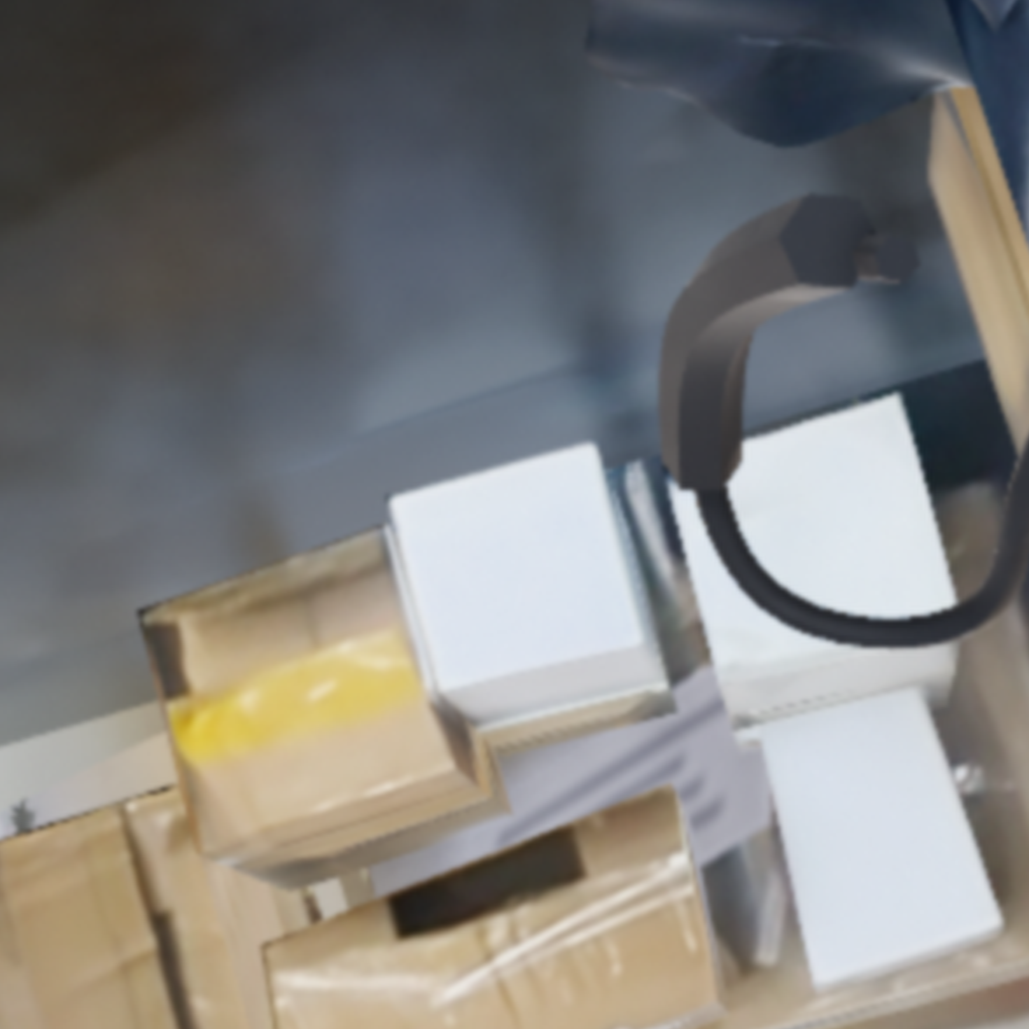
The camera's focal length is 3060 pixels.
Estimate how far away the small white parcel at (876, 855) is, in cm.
126.5
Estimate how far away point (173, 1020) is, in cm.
137.7
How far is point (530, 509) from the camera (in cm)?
119.5
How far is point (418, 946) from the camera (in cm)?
124.4
